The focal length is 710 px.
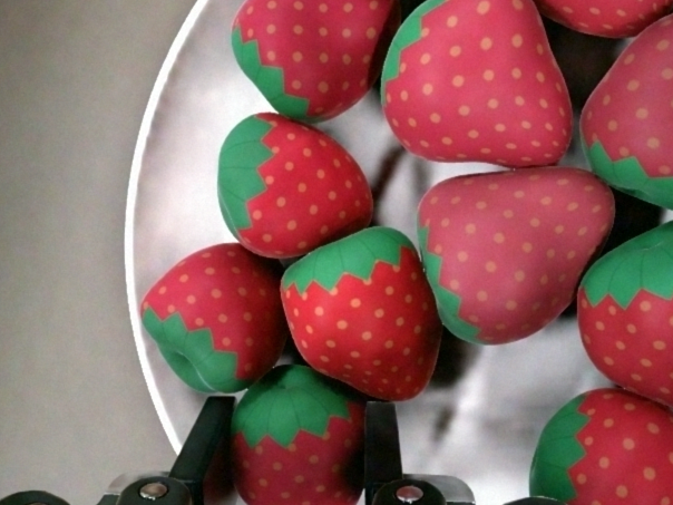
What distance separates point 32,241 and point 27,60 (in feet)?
0.174

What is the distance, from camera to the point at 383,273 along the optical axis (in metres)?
0.140

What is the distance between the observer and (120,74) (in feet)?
0.640

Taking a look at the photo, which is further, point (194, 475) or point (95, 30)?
point (95, 30)

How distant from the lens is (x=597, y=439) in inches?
5.06

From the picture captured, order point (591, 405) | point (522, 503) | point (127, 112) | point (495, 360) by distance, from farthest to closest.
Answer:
1. point (127, 112)
2. point (495, 360)
3. point (591, 405)
4. point (522, 503)

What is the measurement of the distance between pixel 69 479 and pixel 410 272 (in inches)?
4.98

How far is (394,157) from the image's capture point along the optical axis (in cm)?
16.7

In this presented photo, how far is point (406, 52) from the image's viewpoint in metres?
0.134

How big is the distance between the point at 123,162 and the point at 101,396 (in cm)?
6.7

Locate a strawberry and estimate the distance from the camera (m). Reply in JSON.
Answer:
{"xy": [196, 328], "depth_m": 0.146}

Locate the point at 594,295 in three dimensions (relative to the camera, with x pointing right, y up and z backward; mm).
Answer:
(47, -8, -132)

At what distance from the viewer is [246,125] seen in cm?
14.7

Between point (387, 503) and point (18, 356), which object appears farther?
point (18, 356)

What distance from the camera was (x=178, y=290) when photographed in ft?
0.485

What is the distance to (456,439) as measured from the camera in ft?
0.536

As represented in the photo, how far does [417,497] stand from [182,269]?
0.225 ft

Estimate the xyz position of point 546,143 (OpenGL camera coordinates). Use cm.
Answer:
(4.0, 2.1, -13.5)
